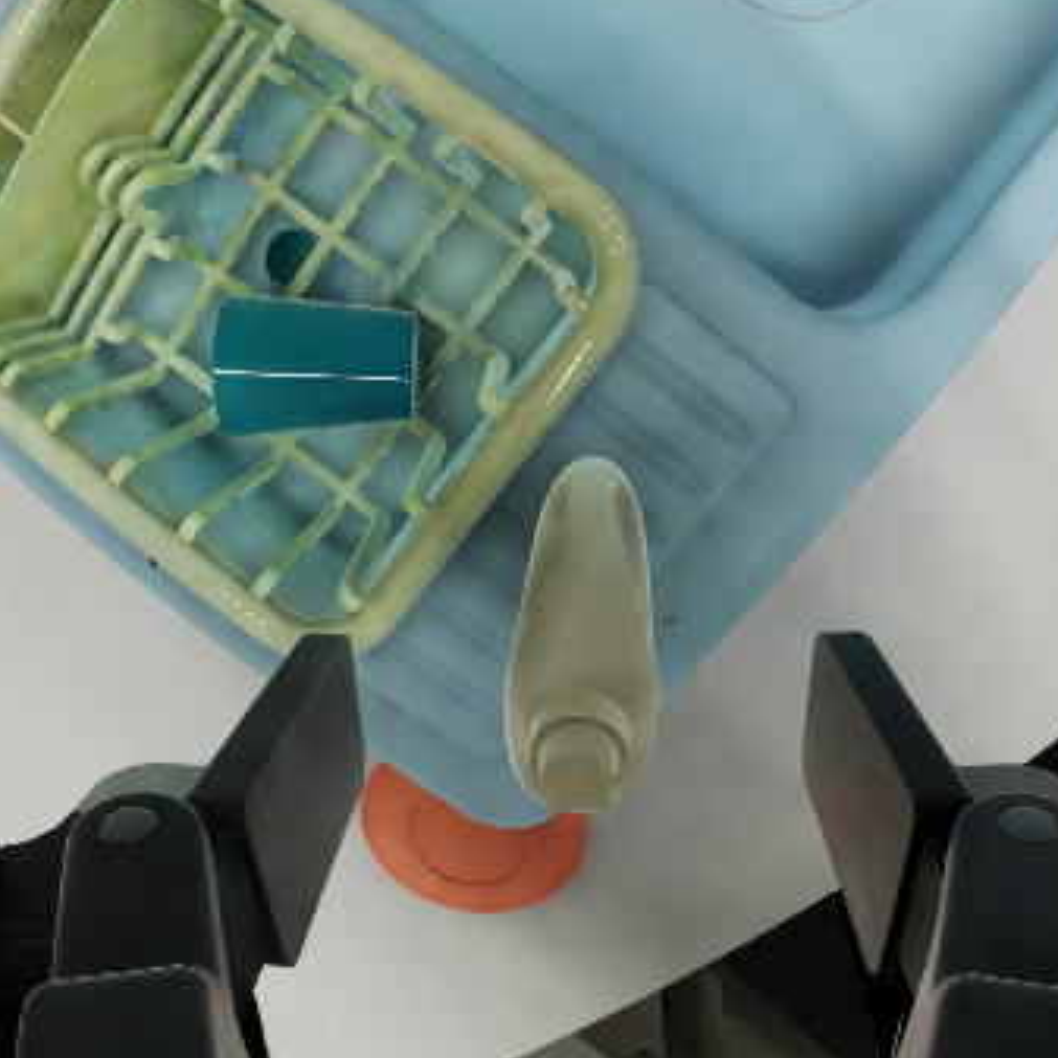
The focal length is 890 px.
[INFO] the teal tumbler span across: 3 centimeters
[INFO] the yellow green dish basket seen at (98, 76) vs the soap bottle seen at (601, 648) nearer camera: the soap bottle
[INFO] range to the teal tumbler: 22 centimeters
